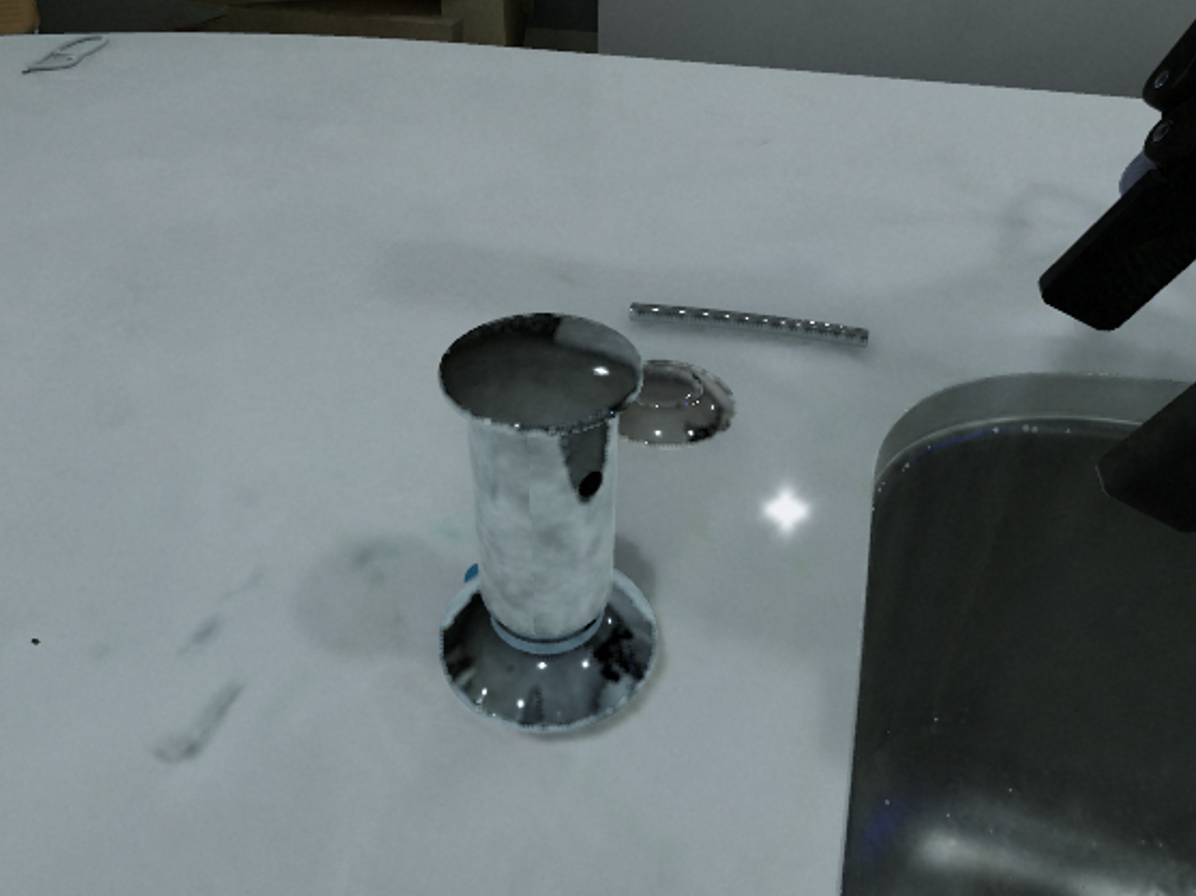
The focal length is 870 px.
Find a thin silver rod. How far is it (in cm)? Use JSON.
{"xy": [779, 324], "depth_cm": 31.5}
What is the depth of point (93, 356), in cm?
31.2
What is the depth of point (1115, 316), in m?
0.215
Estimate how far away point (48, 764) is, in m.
0.182
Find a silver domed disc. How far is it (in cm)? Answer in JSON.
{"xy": [669, 395], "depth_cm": 27.6}
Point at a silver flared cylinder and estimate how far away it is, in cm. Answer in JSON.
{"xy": [530, 389], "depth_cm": 15.2}
